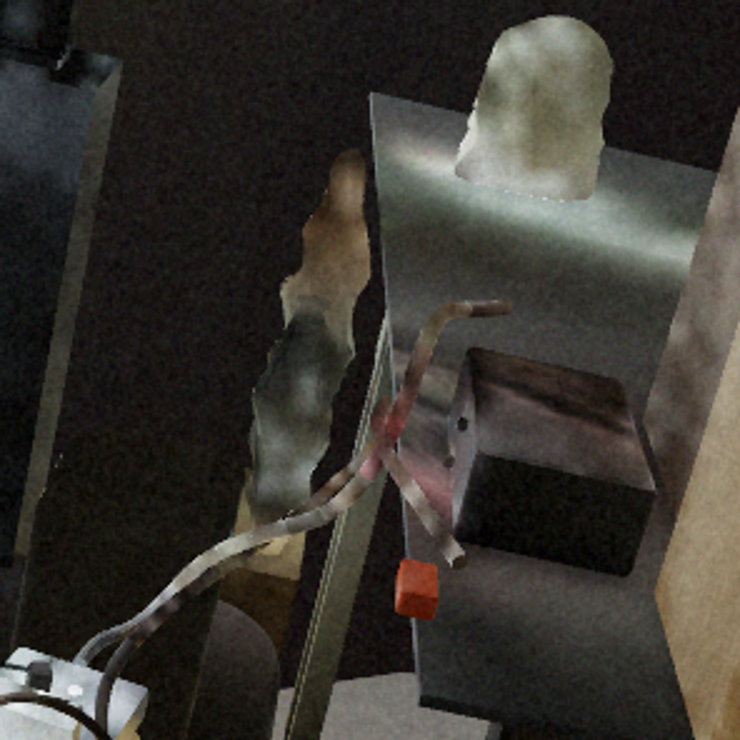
Can you estimate how far the black case located at 548,483 is from the branching cord located at 376,421 in meters?
=> Approximately 0.11m.
Tell me the distance from the viewpoint to the black case located at 548,483. (Unit: meters)
=> Maybe 0.75m.
Which is nearer to the camera, would you say: the spot at pixel 513,148 or the branching cord located at 376,421?
=> The branching cord located at 376,421 is in front.
What's the straight distance from the spot at pixel 718,541 over to the spot at pixel 353,221 in meters?
=> Somewhere around 0.92m.
Say whether the spot at pixel 8,316 sits closer to the lens than the spot at pixel 718,541 does.
=> No
Say the depth of the spot at pixel 293,436. (Unit: meters)
=> Around 1.59m.
Answer this for the image: the spot at pixel 281,558 closer to the camera than the spot at pixel 21,48?
=> No
What's the depth to the spot at pixel 353,221 in meters?
=> 1.56m.
